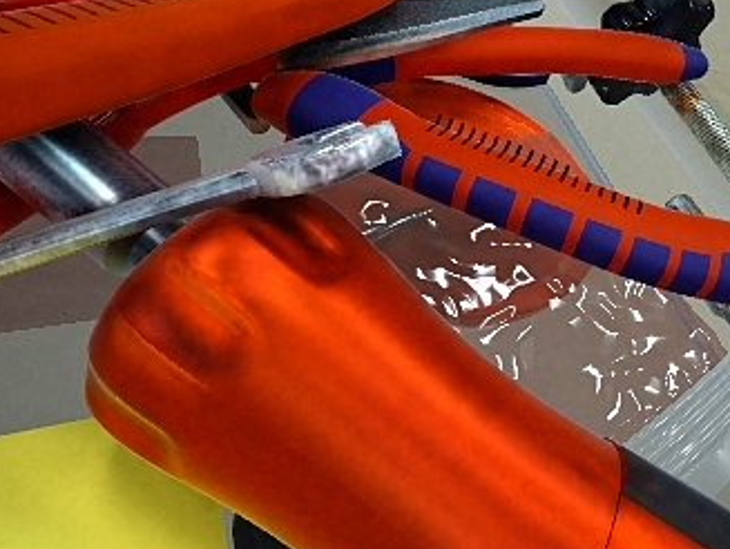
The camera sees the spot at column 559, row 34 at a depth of 0.100m.
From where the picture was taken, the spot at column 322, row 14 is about 0.074m away.
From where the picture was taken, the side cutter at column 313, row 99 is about 0.076m away.
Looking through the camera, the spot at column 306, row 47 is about 0.087m away.
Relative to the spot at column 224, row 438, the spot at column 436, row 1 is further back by 0.057m.
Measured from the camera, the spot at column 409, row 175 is 0.070m away.
